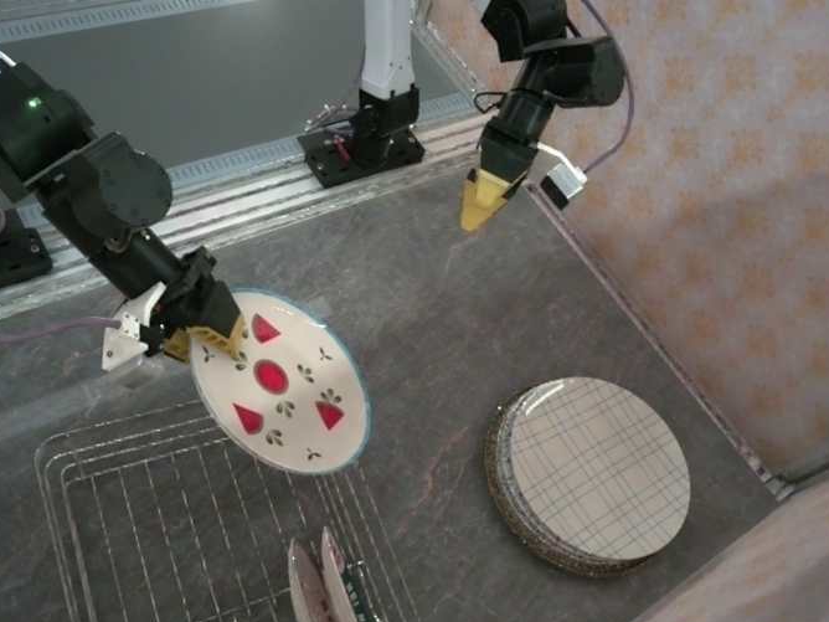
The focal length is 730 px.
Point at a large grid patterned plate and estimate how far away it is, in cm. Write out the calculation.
Pixel: (565, 457)
Edges: (528, 396), (671, 539)
Size in the image = sqrt((671 - 528)^2 + (539 - 396)^2) = 202 px
True size ≈ 25.3 cm
Depth = focal length * true size / size in the image = 730 * 25.3 / 202 = 91.4 cm
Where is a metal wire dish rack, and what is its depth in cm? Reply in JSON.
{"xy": [68, 436], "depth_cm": 74.3}
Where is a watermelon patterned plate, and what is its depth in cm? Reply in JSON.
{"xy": [324, 414], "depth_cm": 72.9}
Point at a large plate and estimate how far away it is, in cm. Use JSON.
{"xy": [498, 457], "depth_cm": 94.2}
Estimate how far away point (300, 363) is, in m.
0.747
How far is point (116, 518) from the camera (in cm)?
82.1
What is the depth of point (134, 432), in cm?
87.4
